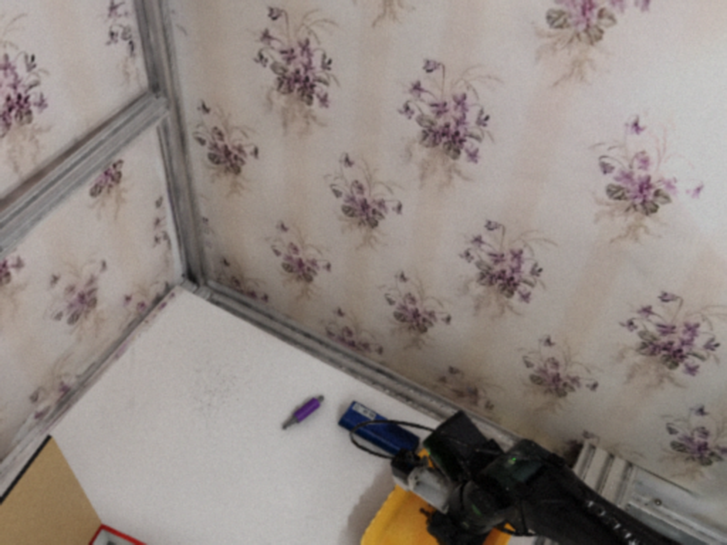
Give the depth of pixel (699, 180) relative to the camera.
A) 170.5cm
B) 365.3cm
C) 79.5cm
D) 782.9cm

C)

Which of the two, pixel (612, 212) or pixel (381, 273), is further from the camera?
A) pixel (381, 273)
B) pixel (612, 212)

A)

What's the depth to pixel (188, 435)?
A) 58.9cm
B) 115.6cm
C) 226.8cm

B)

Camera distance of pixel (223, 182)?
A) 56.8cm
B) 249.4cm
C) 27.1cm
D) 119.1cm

D)

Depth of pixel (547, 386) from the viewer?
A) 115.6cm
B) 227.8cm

A)

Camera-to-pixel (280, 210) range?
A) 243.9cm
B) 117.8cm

B)

